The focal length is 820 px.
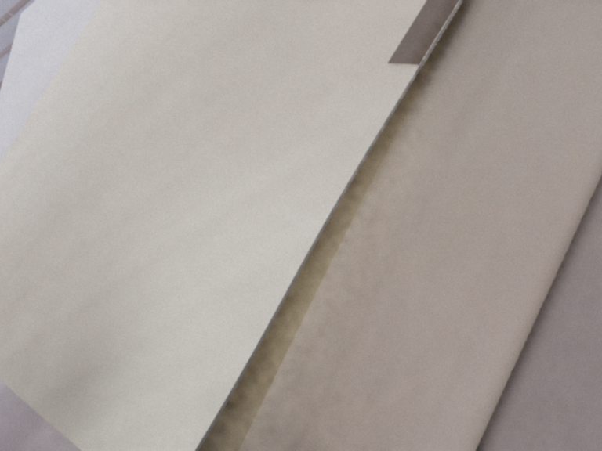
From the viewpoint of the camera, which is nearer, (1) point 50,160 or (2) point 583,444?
(2) point 583,444

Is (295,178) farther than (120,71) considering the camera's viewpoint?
No

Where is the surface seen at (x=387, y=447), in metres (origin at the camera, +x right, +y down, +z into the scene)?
(0.024, 0.062, 0.231)

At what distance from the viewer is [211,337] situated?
0.707 ft

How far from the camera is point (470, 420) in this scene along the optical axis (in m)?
0.242

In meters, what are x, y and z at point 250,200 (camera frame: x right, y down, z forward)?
(-0.014, -0.007, 0.235)

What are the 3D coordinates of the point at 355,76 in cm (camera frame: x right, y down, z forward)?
(1.6, -4.3, 23.6)

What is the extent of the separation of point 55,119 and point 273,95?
0.151 meters

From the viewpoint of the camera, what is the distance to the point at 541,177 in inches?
9.96

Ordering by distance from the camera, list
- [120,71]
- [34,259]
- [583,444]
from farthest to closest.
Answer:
[120,71] → [34,259] → [583,444]

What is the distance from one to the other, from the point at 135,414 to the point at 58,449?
17.6 centimetres

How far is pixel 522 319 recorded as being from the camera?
0.249 meters

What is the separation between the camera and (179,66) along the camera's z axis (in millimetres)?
306

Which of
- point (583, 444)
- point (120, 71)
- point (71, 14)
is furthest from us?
point (71, 14)

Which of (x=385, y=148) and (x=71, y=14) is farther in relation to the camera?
(x=71, y=14)

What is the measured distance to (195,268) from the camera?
0.236 metres

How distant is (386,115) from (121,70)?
0.159 metres

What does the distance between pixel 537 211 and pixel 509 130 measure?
0.086ft

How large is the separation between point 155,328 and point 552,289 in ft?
0.393

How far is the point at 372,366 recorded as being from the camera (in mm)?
231

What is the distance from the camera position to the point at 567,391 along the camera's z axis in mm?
234

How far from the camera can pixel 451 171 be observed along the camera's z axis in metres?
0.242
